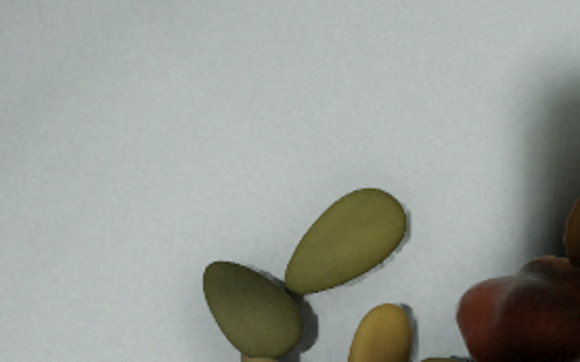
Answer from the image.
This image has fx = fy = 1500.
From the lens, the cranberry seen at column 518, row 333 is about 0.12 metres away.
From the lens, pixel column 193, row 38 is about 0.13 metres away.
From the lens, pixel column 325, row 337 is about 0.13 metres away.
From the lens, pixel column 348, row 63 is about 0.13 metres away.
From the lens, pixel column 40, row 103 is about 0.13 metres away.
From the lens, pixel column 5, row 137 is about 0.12 metres away.
